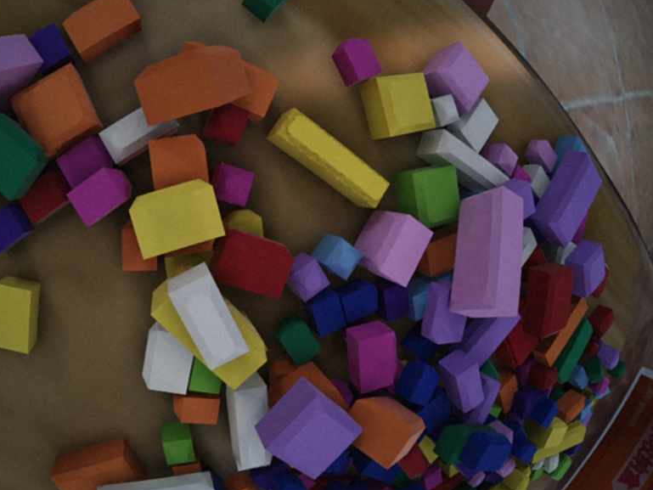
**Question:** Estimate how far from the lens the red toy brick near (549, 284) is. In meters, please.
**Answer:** It's about 0.120 meters away.

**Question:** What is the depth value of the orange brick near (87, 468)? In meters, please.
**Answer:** Roughly 0.078 meters.

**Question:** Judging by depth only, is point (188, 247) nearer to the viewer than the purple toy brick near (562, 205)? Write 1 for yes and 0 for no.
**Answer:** 1

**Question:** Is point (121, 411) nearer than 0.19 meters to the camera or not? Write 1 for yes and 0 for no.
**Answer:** 1

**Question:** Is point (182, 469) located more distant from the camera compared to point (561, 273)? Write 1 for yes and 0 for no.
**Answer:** 0

